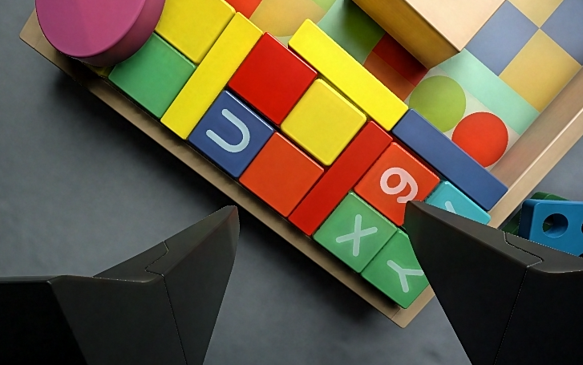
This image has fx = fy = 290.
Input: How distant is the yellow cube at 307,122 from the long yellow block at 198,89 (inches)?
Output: 2.0 inches
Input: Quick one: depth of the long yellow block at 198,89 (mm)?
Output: 127 millimetres
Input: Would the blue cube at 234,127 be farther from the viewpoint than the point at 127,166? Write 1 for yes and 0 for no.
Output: 0
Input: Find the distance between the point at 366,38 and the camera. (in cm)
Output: 15.1 centimetres
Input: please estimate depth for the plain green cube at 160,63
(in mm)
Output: 126 millimetres
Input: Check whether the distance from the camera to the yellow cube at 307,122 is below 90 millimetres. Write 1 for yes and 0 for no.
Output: 0
